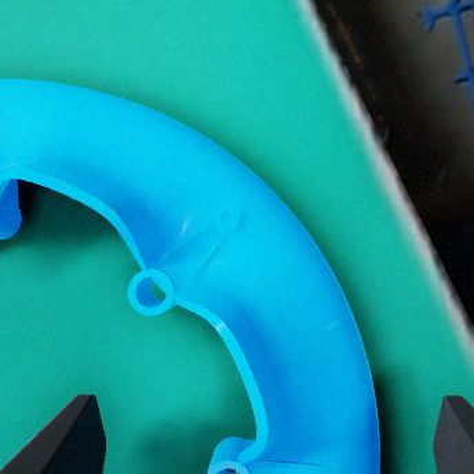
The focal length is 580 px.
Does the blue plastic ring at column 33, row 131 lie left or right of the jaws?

Left, I think.

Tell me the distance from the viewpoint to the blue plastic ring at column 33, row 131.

The depth is 10.2 cm.

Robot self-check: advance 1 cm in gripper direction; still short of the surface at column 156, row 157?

Yes

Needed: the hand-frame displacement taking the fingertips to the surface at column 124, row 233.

Shift 2.3 cm to the left, 3.3 cm up and 0.9 cm forward.

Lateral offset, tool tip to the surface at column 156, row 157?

2.0 cm to the left, roughly.

